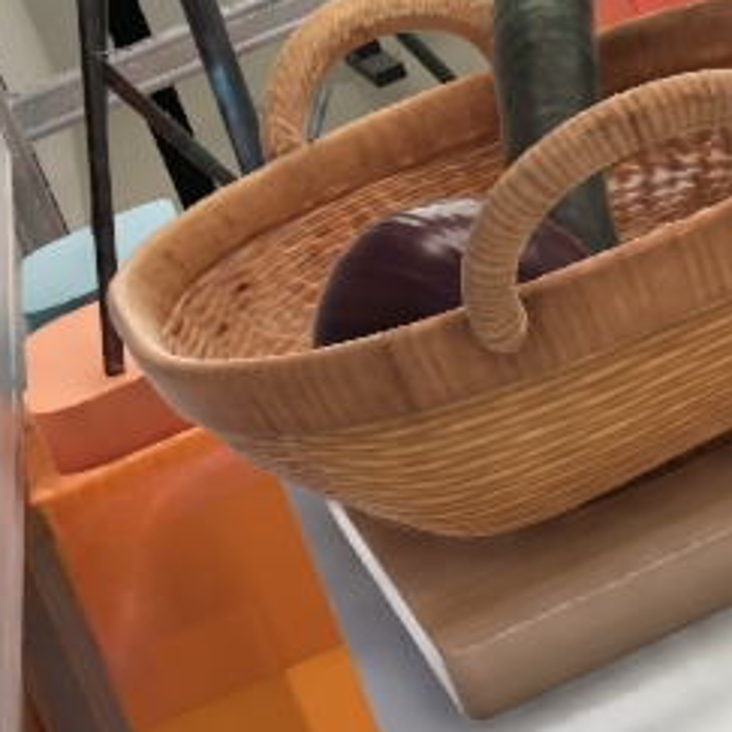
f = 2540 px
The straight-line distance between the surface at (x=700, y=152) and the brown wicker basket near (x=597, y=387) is 12.4 inches.
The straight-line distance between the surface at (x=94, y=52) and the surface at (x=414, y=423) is 34.9 inches.
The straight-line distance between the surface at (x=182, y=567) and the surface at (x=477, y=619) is 31.6 inches.
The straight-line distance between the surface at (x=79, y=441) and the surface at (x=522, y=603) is 31.9 inches.
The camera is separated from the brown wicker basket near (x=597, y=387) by 26.0 inches.
